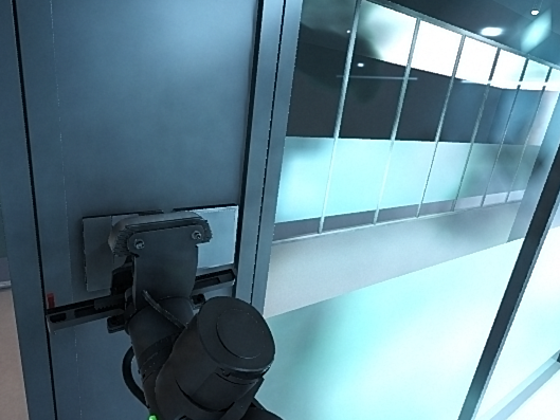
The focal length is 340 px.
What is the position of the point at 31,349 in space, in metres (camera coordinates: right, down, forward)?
(-0.270, 0.151, 0.368)

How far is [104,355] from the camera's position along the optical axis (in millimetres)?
430

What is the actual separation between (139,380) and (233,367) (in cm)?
33.7

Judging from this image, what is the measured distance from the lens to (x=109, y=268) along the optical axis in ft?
1.260

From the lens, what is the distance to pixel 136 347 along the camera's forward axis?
282mm

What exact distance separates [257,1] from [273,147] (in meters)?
0.172

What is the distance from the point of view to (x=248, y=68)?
1.350 feet

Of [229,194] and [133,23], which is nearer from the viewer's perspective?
[133,23]

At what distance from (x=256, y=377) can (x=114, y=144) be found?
27.2 centimetres

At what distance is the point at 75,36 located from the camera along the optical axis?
30.6 centimetres

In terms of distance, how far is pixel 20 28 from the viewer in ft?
0.900

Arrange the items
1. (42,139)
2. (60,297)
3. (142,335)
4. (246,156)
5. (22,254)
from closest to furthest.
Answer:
1. (142,335)
2. (42,139)
3. (22,254)
4. (60,297)
5. (246,156)

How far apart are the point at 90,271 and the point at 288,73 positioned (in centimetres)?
33.1

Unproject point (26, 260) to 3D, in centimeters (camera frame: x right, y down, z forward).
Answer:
(-25.3, 5.0, 33.7)

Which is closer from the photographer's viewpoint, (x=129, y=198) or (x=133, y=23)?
(x=133, y=23)

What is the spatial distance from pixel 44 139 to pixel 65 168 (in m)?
0.036

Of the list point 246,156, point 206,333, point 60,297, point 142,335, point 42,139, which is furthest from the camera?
point 246,156

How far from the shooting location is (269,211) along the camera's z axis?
1.609 ft

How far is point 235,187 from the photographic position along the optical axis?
1.502ft

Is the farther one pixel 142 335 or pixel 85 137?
pixel 85 137

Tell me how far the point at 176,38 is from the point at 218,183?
17.2 centimetres

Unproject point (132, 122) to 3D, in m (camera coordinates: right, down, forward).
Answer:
(-0.157, -0.093, 0.358)

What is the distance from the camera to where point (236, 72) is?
0.405 m
